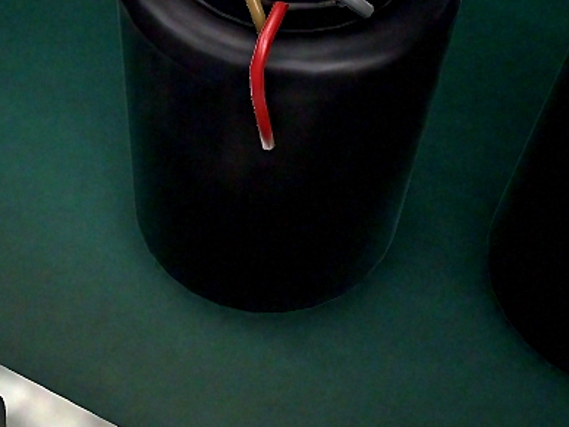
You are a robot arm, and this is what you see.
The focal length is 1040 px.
**Question:** Depth reading at the black cylinder at (x=219, y=172), in inches? Roughly is fine.
**Answer:** 8

**Question:** Which object has the greater depth, pixel (x=421, y=65) or pixel (x=106, y=214)?
**Answer:** pixel (x=106, y=214)

**Question:** how far past pixel (x=226, y=109) is pixel (x=220, y=369), depth-wise
Give it in inches. Roughly is fine.
**Answer:** 2

